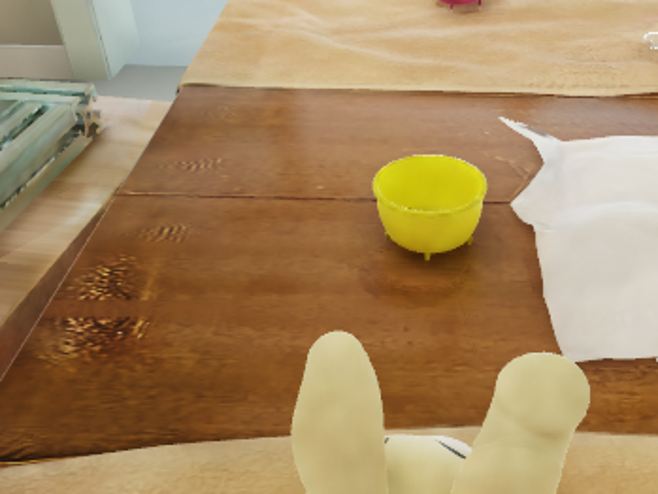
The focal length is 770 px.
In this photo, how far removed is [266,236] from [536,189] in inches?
6.37

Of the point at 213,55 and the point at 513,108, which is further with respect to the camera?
the point at 213,55

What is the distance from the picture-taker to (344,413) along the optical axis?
0.15m

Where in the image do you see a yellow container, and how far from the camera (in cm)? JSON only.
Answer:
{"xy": [408, 197], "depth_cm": 43.3}

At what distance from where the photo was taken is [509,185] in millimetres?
459

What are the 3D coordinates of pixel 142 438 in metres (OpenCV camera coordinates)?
(-0.076, 0.079, 0.322)

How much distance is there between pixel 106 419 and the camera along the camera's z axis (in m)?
0.33

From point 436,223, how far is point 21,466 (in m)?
0.21

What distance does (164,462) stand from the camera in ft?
0.99

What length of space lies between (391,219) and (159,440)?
0.16 metres

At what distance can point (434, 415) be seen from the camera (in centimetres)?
31.9

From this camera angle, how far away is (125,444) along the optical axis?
320 millimetres

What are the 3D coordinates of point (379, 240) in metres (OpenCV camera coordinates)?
(0.029, -0.003, 0.422)

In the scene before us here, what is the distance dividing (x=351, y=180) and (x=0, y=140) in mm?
262

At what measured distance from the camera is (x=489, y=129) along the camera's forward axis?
0.52 meters

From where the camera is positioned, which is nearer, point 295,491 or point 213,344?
point 295,491

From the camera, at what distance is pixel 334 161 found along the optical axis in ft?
1.62

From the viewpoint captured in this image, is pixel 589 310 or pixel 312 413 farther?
pixel 589 310
